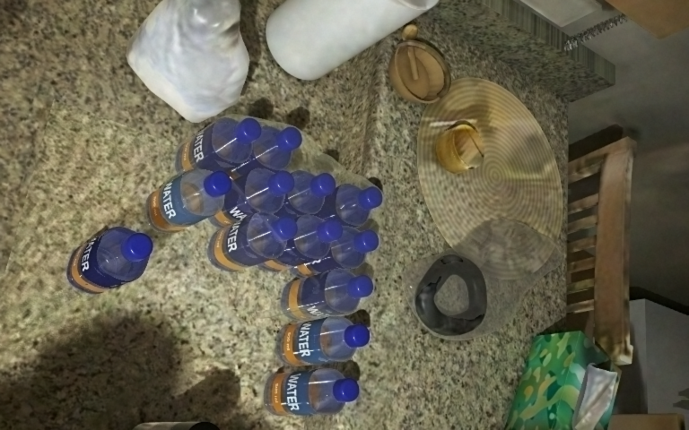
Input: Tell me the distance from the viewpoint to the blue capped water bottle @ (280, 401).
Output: About 106.4 cm from the camera.
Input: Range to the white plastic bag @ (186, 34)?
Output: It's roughly 94.0 cm from the lens.
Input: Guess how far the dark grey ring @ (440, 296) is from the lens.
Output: About 116.2 cm from the camera.
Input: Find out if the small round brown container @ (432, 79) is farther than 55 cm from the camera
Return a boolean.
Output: true
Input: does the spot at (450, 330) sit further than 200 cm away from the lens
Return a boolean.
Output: false
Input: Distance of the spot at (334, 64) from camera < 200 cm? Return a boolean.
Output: true
